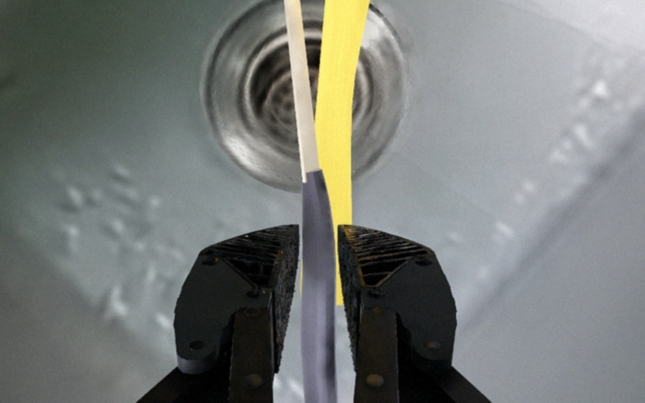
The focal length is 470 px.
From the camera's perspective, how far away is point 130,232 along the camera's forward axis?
251mm

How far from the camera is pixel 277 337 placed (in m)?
0.130

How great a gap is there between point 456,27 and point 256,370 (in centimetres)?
22.1

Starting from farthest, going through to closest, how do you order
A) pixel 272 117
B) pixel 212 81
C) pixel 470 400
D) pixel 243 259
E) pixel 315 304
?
pixel 272 117 → pixel 212 81 → pixel 315 304 → pixel 243 259 → pixel 470 400

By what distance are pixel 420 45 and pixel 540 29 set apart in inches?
2.52

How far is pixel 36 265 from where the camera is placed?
9.58 inches

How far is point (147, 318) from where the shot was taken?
0.818 ft

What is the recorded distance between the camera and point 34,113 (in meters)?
0.250

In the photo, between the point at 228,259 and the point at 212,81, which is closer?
the point at 228,259

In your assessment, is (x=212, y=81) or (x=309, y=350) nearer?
(x=309, y=350)

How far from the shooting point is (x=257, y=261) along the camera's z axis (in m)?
0.141

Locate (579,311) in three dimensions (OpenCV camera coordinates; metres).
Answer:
(0.110, 0.047, 0.202)

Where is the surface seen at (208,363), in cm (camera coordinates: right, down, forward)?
(-2.4, 3.4, 9.9)

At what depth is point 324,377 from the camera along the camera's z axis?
0.173 meters

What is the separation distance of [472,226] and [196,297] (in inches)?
6.79

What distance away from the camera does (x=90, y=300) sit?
0.246 m

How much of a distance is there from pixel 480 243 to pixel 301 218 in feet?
0.315
